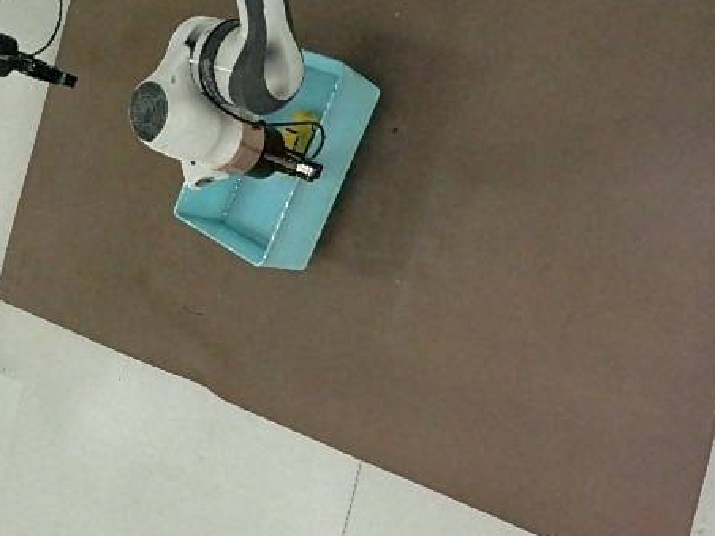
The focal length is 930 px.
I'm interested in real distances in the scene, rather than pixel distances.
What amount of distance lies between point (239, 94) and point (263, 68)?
0.041 m

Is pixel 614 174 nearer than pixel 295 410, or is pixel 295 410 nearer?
pixel 614 174

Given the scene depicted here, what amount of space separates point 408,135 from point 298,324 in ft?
1.160

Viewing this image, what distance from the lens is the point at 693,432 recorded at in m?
1.141

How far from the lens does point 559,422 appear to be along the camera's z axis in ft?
4.061

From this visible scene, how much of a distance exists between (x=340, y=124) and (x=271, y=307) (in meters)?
0.365

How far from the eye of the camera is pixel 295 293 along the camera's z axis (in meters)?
1.540

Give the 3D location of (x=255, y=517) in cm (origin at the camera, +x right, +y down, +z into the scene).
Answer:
(-16.8, 40.4, 151.7)

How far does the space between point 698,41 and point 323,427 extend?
2.456ft

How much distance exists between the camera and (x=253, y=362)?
156.6cm

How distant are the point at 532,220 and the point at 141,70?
96.9cm

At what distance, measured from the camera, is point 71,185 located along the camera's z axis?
1.983 meters

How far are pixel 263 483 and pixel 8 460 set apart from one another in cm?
75.4

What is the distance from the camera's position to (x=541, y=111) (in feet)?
4.334

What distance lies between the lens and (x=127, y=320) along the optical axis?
70.51 inches

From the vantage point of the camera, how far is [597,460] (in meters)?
1.202

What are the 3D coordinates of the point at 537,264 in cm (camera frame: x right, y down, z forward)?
(23.5, -0.5, 129.0)

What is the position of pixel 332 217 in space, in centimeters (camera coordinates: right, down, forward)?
(-4.3, -8.3, 151.7)

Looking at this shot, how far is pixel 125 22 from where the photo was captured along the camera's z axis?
195.7 centimetres

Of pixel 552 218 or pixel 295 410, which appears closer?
pixel 552 218
